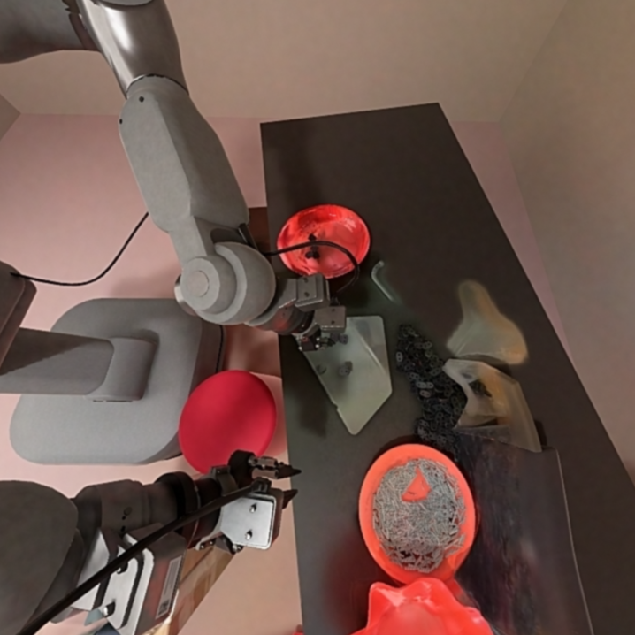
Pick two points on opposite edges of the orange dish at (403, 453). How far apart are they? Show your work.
Physical size ~ 19.7 cm
Edges: (359, 513), (474, 513)
Size in the image = 474 - 359 = 115 px
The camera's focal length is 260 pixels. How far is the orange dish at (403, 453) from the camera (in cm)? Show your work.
Depth = focal length * physical size / size in the image = 260 * 19.7 / 115 = 44.5 cm
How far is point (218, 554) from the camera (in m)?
0.782
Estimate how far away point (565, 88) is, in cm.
126.2
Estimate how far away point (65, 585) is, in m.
0.169
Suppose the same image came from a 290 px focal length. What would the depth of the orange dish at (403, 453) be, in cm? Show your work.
Depth = focal length * physical size / size in the image = 290 * 19.7 / 115 = 49.7 cm
